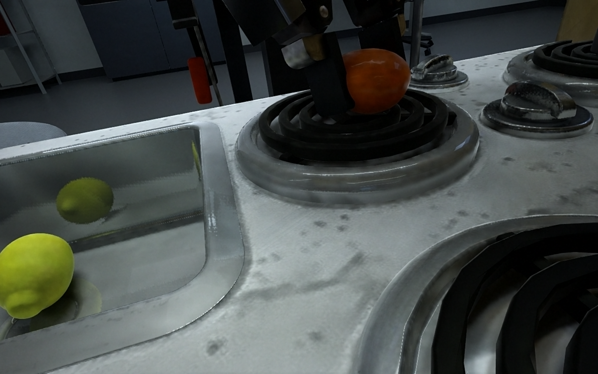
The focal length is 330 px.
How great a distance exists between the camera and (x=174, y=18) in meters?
0.304

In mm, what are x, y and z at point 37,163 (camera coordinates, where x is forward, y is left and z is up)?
(220, 177, 16)

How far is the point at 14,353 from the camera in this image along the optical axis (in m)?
0.092

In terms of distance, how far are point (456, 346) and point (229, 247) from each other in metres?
0.081

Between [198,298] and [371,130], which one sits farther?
[371,130]

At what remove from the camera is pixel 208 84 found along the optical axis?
1.368ft

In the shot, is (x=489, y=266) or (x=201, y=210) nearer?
(x=489, y=266)

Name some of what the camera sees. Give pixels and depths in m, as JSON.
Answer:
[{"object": "stove knob", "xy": [438, 70], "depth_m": 0.251}, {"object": "lemon", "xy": [32, 261], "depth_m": 0.182}, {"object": "hob knob", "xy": [521, 102], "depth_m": 0.181}]

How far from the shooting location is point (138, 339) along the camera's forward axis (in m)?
0.093

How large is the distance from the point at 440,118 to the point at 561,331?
10.6 centimetres

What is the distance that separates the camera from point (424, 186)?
0.137 m

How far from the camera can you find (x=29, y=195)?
0.742 feet

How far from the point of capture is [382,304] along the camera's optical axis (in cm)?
8.2

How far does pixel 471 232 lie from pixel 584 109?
0.144m

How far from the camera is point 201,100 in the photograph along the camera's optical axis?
1.389 ft

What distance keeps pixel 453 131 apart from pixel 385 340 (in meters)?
0.128

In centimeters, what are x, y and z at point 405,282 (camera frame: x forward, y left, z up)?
(8.5, -2.8, -2.5)

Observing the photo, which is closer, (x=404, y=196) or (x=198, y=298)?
(x=198, y=298)
